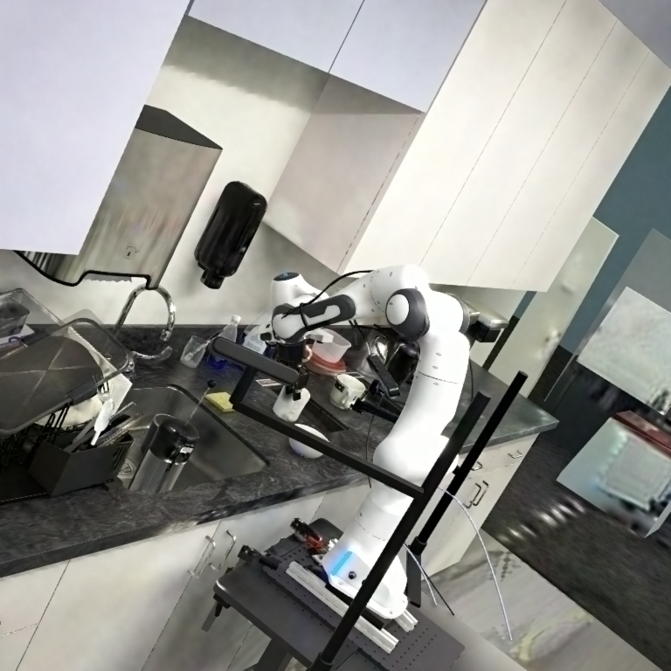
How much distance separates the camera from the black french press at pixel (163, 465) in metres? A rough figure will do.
2.3
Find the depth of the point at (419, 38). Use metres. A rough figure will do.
2.4
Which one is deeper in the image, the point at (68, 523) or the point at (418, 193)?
point at (418, 193)
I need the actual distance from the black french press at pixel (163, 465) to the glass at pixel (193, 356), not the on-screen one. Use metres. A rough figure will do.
0.6
